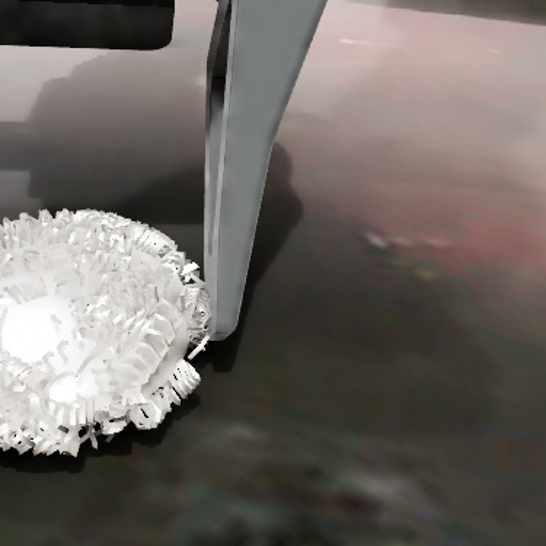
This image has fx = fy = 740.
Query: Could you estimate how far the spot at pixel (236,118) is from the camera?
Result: The camera is separated from the spot at pixel (236,118) by 0.121 metres.
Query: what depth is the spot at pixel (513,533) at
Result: From where the picture was taken, the spot at pixel (513,533) is about 0.119 metres away.
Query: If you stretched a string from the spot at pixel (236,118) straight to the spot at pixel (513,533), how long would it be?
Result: A string stretched from the spot at pixel (236,118) to the spot at pixel (513,533) would measure 0.077 metres.
